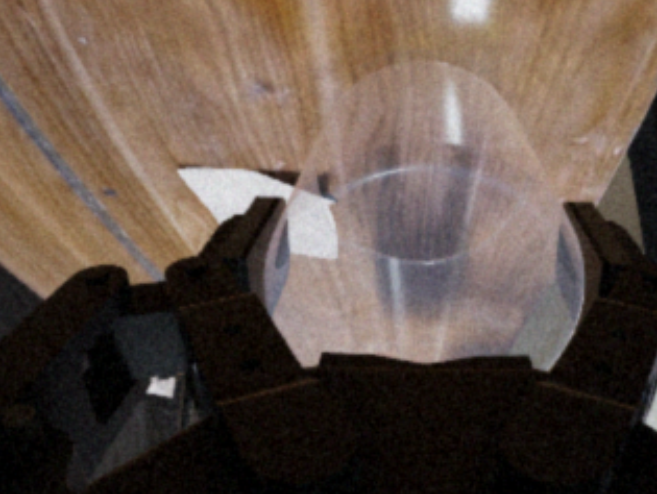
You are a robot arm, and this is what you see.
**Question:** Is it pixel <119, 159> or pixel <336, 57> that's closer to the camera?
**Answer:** pixel <336, 57>

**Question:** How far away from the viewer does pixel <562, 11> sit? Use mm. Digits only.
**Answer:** 297

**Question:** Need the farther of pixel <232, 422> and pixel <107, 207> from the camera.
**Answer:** pixel <107, 207>

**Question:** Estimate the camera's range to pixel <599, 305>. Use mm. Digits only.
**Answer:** 84

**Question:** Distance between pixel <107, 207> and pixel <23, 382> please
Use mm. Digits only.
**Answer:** 534

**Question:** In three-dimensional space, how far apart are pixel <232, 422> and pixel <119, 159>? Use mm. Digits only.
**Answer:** 472

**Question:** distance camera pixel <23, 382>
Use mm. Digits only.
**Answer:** 80

